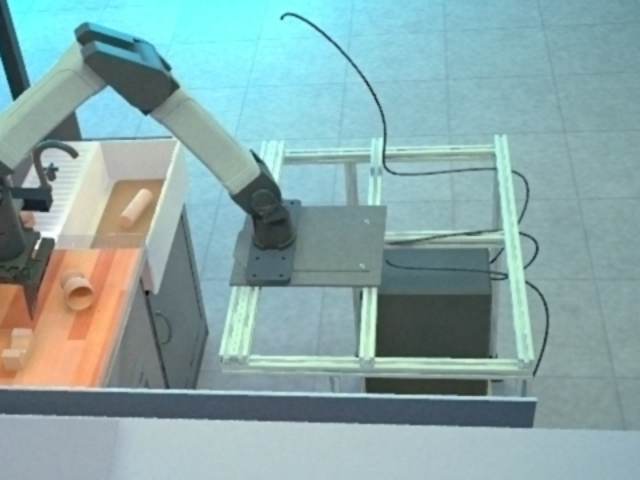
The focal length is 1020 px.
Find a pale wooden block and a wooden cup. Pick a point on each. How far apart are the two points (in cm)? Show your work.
Pale wooden block: at (27, 342), depth ≈ 156.8 cm
Wooden cup: at (72, 291), depth ≈ 163.9 cm
Offset in the image plane ≈ 9.5 cm
Depth offset = 163.9 - 156.8 = 7.1 cm
Total distance = sqrt(offset in the image plane^2 + depth offset^2) = sqrt(9.5^2 + 7.1^2) = 11.9 cm
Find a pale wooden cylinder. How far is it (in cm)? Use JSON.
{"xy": [140, 198], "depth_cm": 197.4}
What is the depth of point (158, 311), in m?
1.87
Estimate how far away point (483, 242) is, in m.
1.60
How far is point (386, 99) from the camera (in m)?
3.04
